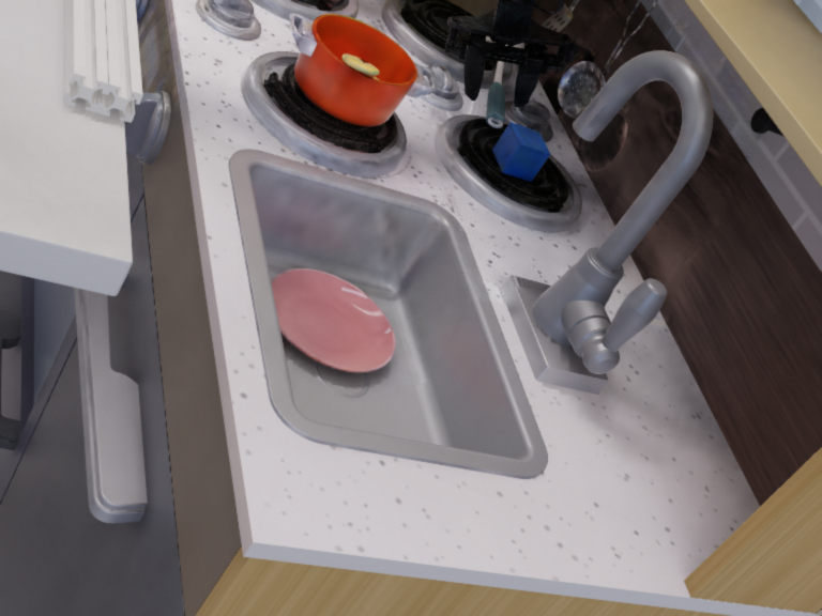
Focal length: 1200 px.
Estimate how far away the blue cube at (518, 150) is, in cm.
96.5
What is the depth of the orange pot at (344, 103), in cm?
86.2
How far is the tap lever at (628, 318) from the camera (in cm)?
78.1
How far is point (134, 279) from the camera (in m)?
0.87
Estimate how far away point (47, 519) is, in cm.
93.7
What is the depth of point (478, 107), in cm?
105.9
